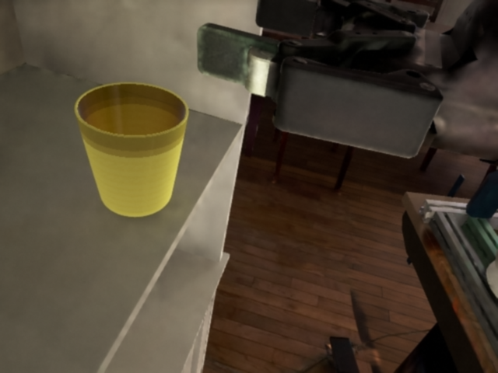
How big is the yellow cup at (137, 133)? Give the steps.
True span ≈ 10.3 cm
Edges: (123, 82), (159, 209)
Apparent span = √((159 − 123)² + (209 − 82)²) = 132 px
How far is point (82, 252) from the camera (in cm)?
27.0
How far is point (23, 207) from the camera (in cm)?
29.3
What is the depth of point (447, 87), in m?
0.160
